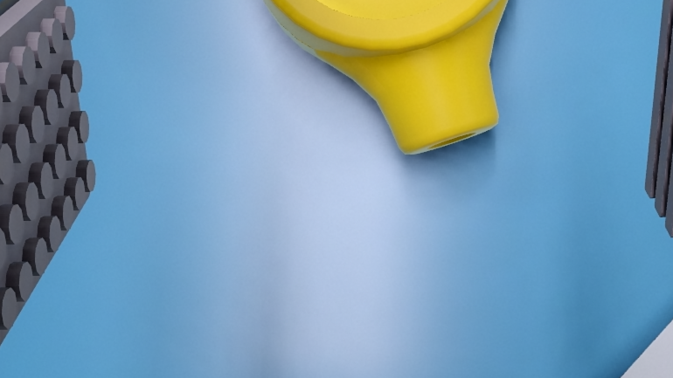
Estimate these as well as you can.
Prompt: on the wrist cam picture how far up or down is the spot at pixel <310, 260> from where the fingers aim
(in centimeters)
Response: That's 7.9 cm down, gripper frame.

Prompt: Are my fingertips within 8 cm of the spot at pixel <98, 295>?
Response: No.

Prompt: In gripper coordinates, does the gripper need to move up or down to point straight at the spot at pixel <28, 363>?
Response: Move down.

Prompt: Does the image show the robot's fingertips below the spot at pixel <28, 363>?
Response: No.

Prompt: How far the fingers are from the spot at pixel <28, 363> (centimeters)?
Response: 15.7 cm away.

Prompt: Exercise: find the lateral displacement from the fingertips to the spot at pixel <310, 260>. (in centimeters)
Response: That's 1.6 cm left.

